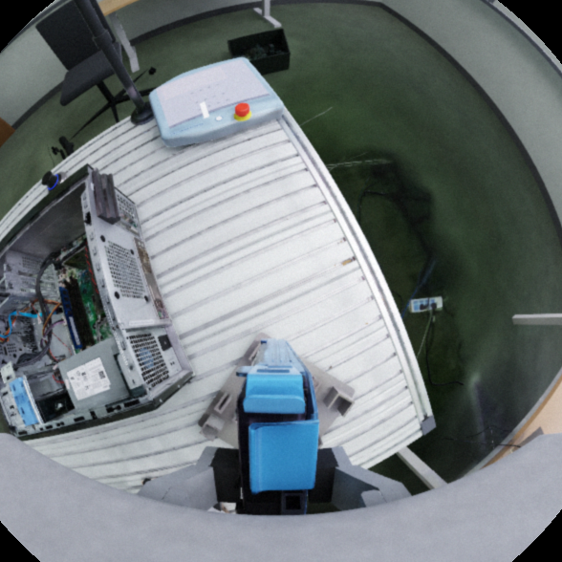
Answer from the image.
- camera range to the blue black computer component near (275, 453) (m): 0.062
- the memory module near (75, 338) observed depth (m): 0.363
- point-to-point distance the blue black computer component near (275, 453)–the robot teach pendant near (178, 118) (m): 0.572
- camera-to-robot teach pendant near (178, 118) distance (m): 0.418
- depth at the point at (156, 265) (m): 0.428
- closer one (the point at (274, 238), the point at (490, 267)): point at (274, 238)
